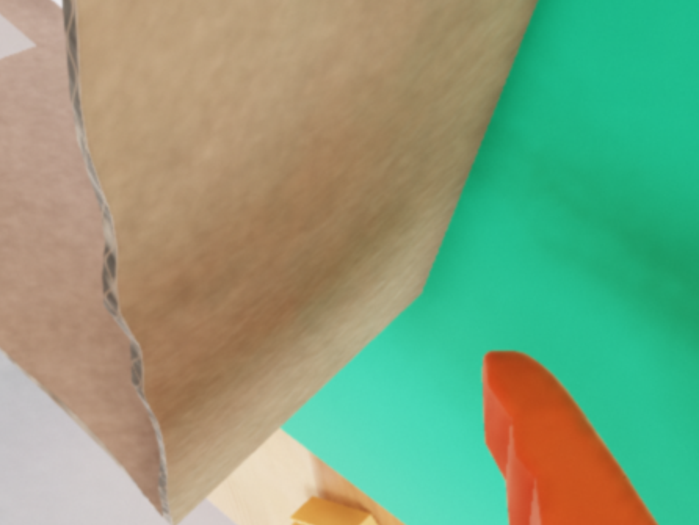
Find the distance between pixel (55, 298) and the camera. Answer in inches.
Close to 6.9 in.
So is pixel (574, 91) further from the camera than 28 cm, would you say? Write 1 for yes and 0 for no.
0
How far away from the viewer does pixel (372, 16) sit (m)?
0.090 m or so.
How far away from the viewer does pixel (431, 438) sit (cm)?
Roughly 21.1 cm from the viewpoint.
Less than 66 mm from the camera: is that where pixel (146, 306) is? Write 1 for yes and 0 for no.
0
